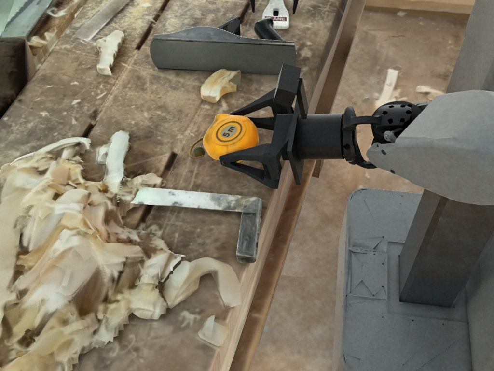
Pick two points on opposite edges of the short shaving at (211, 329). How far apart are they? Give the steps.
Actual size ≈ 3.1 cm
Edges: (203, 324), (227, 338)
Size in pixels = √((227 − 203)² + (338 − 324)²) = 28 px
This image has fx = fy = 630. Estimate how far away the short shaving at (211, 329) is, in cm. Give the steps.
Depth = focal length × actual size / size in pixels = 630 × 3.1 / 28 = 69.8 cm
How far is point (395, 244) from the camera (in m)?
1.51
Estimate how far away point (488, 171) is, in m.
0.62
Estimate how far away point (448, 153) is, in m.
0.65
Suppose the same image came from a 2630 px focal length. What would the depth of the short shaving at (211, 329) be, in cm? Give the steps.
Depth = focal length × actual size / size in pixels = 2630 × 3.1 / 28 = 291.2 cm
